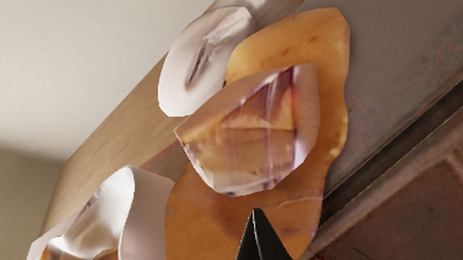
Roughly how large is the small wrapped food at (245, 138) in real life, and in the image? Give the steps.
Real size ≈ 14.6 cm
Endpoints: (197, 171), (318, 90)
Size in the image = √((318 - 197)² + (171 - 90)²) = 146 px
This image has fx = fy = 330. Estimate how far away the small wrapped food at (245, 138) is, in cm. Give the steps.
Depth = focal length × real size / size in the image = 330 × 14.6 / 146 = 33.0 cm
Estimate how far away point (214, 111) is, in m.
0.38
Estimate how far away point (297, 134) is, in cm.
29.6
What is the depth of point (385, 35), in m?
0.31
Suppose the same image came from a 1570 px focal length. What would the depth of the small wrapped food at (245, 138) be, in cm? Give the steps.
Depth = focal length × real size / size in the image = 1570 × 14.6 / 146 = 157.0 cm
